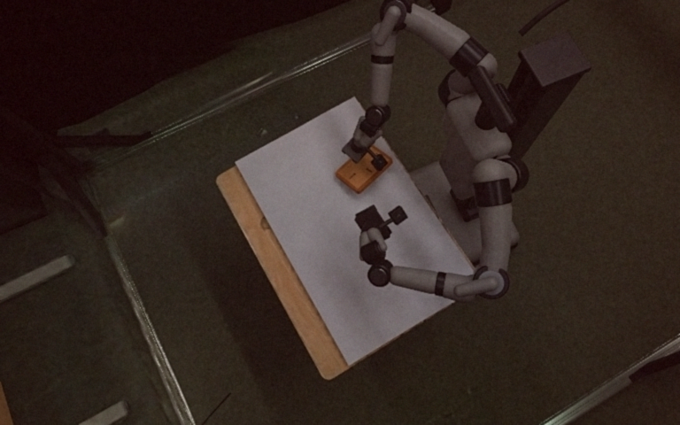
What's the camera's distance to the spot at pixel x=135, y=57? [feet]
around 7.3 feet
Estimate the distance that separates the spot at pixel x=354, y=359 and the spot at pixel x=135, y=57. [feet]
around 5.6 feet
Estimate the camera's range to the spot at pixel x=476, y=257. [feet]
around 6.6 feet
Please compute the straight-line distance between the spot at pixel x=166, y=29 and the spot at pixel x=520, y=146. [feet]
around 5.4 feet
